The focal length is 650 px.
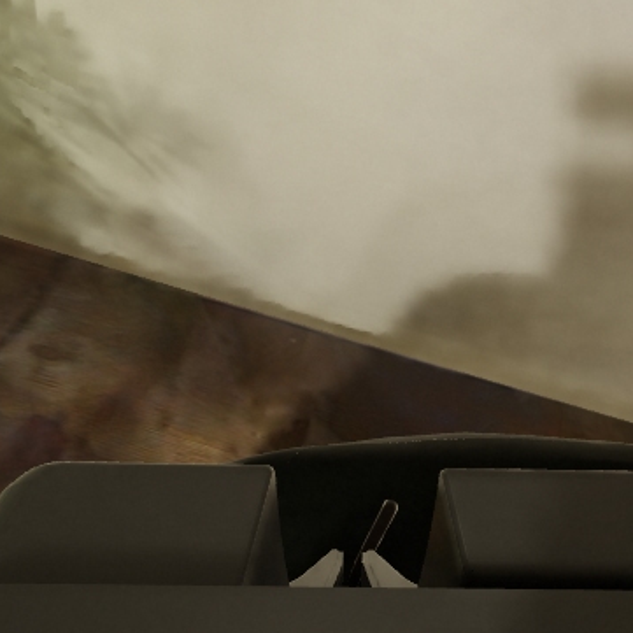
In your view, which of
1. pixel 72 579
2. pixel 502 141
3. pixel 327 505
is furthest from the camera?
pixel 502 141

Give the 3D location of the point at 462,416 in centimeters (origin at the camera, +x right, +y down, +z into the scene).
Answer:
(14.2, 9.4, 63.0)

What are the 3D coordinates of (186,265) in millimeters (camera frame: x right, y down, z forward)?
(-132, -55, 683)

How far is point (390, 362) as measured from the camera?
65.1cm

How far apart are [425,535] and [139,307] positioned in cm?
51.8

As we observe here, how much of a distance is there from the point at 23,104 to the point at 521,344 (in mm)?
482

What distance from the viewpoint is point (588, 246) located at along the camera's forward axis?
1.508ft

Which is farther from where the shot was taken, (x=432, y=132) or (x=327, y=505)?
(x=432, y=132)

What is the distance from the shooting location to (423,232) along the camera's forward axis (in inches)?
19.98

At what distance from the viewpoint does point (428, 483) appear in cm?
21.3

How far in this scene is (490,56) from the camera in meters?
0.34

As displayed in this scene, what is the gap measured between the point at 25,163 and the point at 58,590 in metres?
0.63

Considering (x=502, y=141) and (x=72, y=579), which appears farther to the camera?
(x=502, y=141)

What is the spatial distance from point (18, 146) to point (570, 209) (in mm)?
467

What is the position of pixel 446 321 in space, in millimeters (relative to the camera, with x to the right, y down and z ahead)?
(127, 4, 622)

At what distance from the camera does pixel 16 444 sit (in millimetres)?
607

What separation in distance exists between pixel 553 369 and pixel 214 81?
427mm

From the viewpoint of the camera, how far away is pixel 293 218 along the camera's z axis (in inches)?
21.53

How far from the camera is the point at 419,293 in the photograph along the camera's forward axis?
591mm

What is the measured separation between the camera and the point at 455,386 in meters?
0.64

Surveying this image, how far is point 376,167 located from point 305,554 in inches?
12.42

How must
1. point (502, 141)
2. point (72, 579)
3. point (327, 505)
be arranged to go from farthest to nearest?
point (502, 141) → point (327, 505) → point (72, 579)

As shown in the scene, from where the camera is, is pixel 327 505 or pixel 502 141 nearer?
pixel 327 505
